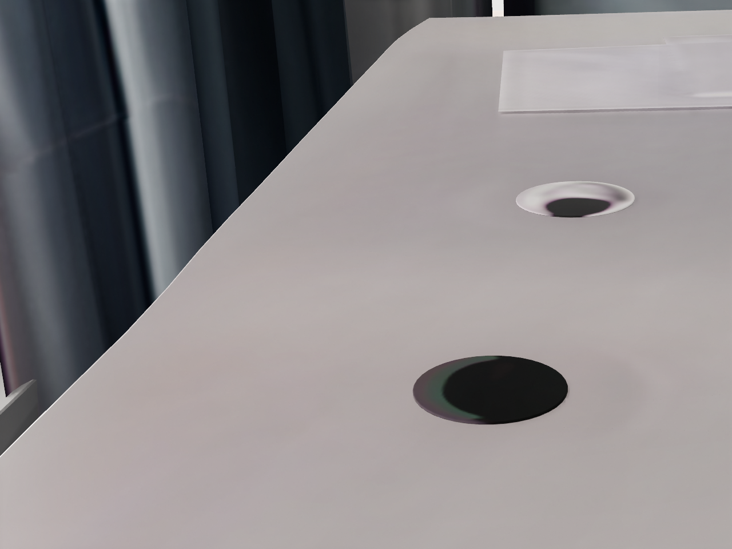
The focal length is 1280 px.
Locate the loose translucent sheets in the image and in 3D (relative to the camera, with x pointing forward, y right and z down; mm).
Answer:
(689,63), at (830, 211, -137)

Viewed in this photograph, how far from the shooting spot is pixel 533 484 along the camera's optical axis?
13.50 inches

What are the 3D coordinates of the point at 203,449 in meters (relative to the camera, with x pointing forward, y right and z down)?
(0.374, -0.048, 0.051)

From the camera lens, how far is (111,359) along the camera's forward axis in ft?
1.45

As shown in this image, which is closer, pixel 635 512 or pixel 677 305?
pixel 635 512

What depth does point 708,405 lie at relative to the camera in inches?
14.94

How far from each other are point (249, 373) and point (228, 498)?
0.265ft

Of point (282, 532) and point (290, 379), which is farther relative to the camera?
point (290, 379)

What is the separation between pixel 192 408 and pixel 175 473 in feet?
0.14

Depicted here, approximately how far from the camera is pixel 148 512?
34.2cm

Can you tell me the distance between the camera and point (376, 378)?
0.41m

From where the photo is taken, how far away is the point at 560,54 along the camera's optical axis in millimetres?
887

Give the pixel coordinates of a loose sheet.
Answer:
[693, 40]

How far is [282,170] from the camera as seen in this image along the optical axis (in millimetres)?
656

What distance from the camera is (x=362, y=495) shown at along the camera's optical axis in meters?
0.34

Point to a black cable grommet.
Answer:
(467, 378)

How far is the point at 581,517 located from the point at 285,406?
0.359 ft

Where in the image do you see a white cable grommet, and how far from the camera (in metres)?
(540, 203), 0.573 metres

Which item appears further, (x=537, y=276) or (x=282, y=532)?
(x=537, y=276)

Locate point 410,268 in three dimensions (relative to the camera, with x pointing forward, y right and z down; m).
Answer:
(0.507, 0.018, -0.002)

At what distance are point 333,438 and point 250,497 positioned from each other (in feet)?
0.12
